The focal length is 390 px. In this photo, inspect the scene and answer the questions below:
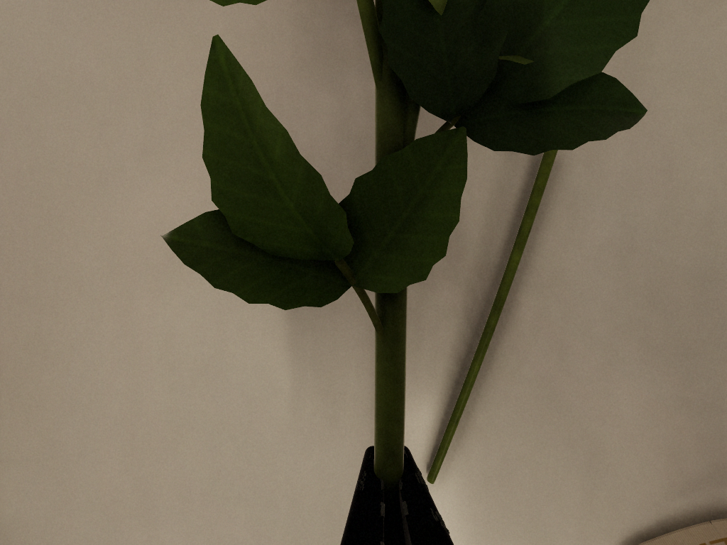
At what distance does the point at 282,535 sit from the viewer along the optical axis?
0.197 metres

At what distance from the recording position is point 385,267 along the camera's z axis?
0.231 feet

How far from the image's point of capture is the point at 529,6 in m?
0.070

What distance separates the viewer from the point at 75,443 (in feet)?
0.699

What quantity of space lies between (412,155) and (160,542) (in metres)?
0.241

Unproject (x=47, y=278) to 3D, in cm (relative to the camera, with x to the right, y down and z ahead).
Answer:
(-17.9, 0.3, 22.2)

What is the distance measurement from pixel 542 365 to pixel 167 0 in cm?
28.5

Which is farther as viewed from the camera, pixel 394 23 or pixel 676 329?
pixel 676 329

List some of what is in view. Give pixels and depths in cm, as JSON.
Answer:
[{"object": "artificial flower stem", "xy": [468, 73], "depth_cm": 7.5}]

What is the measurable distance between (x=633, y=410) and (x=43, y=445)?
30.4cm

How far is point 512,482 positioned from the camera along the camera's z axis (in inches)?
7.32

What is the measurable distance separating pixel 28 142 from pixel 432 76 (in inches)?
10.36

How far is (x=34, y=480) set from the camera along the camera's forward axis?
21.4 cm

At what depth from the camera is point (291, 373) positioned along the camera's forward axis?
202 millimetres

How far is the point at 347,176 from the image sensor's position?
0.206 metres

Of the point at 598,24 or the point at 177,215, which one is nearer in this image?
the point at 598,24

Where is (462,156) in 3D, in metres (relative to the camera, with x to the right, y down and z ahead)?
(0.015, -0.018, 0.060)
